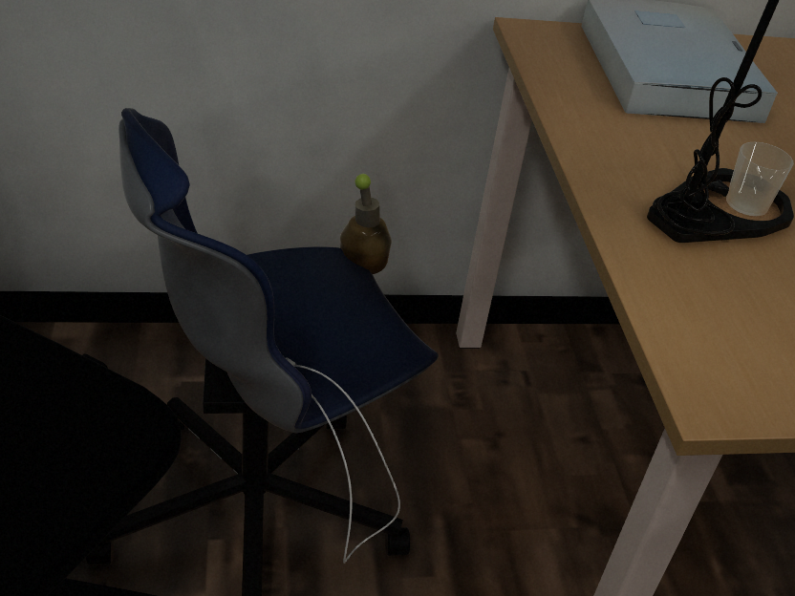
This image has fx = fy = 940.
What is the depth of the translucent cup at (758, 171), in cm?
132.1
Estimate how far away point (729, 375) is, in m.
1.058
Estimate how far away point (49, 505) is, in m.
1.185
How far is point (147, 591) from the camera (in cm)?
159.1
